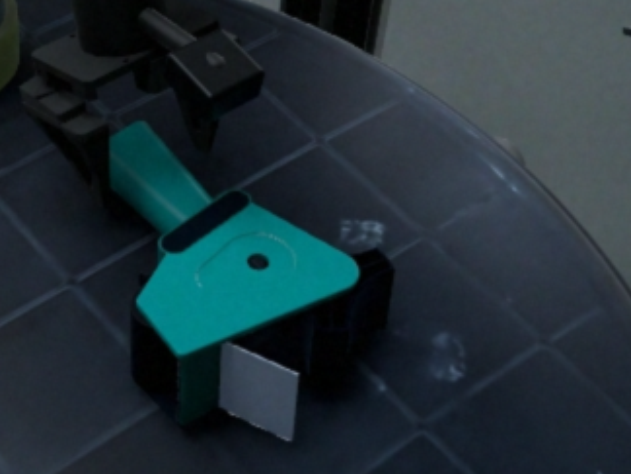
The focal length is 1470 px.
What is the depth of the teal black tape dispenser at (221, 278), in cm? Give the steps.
True size ≈ 12.7 cm
Endpoints: (155, 401), (260, 208)
Apparent size = √((260 - 155)² + (401 - 208)²) = 220 px
Depth = focal length × true size / apparent size = 1470 × 12.7 / 220 = 84.9 cm
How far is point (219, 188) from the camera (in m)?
0.966
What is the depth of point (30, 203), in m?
0.952
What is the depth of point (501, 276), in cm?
92.1
